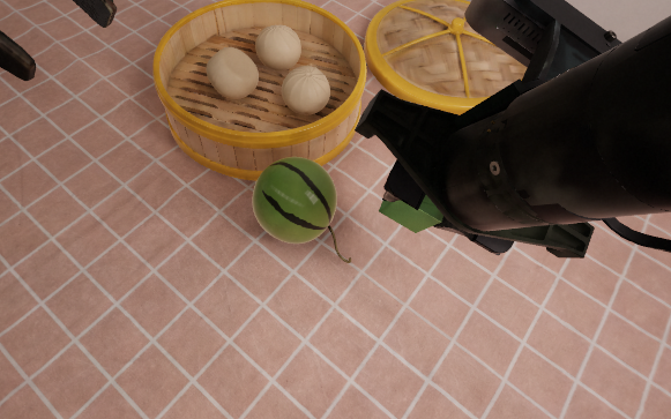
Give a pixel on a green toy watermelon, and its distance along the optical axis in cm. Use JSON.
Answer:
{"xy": [308, 188], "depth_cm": 32.8}

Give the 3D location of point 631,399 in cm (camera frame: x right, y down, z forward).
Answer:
(23.6, 15.2, 33.5)

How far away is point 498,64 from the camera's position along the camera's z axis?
502 mm

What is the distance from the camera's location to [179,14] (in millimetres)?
549

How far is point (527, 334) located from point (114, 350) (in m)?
0.343

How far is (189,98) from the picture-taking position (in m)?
0.434

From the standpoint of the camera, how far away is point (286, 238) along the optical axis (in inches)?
13.60

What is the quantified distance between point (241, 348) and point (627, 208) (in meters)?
0.285

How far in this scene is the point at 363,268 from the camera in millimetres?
374

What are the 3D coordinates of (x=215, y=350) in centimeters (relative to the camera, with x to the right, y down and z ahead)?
(-9.7, 11.4, 32.9)

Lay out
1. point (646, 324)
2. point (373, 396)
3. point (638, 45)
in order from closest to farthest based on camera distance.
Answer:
point (638, 45) < point (373, 396) < point (646, 324)

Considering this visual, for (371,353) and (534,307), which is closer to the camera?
(371,353)

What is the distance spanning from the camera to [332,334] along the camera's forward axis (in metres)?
0.342

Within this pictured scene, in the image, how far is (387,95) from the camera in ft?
0.682

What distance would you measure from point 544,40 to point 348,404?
0.274 metres

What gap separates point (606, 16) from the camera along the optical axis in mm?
518

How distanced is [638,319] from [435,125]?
0.299m

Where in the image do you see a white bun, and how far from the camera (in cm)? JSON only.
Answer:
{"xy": [229, 74], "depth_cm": 40.1}

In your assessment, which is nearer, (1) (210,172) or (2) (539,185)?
(2) (539,185)
